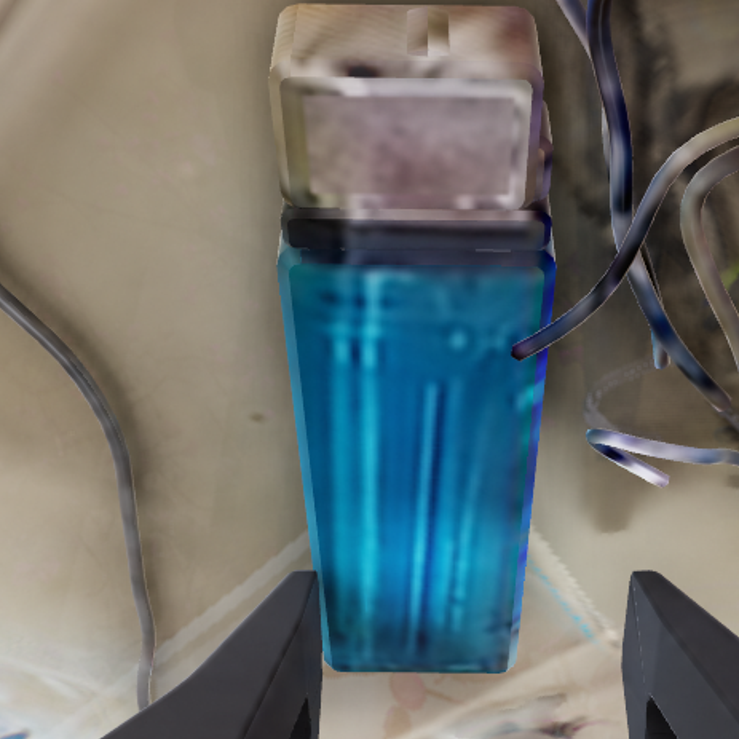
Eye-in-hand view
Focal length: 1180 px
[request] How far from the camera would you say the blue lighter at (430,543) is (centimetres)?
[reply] I'd estimate 12.7 cm.
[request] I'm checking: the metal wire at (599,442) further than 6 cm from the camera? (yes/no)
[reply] Yes.
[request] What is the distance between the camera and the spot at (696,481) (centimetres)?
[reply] Maybe 13.6 cm.
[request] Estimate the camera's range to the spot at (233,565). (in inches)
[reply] Depth: 5.9 in.
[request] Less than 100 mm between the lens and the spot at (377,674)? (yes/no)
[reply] No.
